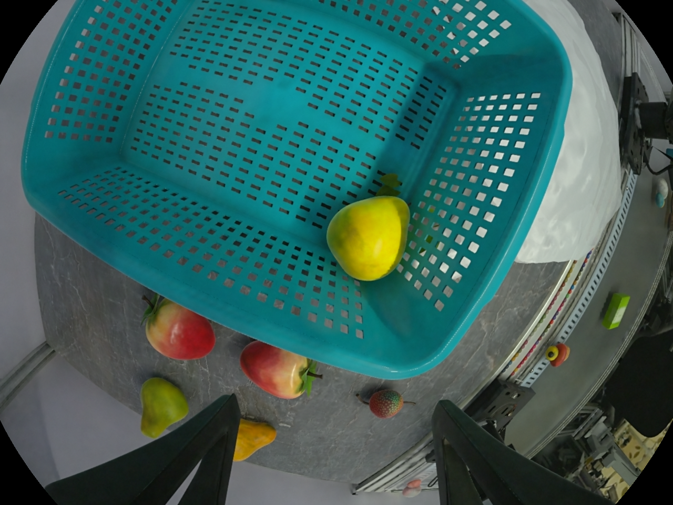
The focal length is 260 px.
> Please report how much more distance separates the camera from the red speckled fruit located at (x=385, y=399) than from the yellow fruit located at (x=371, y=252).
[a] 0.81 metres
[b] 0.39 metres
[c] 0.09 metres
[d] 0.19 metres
[c]
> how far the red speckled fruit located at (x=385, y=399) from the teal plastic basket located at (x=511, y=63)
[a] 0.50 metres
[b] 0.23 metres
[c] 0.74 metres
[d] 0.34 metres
[d]
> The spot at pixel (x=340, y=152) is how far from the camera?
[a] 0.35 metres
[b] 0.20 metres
[b]
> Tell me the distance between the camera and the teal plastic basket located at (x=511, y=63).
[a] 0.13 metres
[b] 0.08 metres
[a]
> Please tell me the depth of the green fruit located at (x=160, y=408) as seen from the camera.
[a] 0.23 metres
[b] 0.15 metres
[a]
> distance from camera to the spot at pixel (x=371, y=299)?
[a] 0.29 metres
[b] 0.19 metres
[b]
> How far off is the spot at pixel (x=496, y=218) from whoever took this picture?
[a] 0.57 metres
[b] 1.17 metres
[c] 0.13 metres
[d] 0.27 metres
[c]
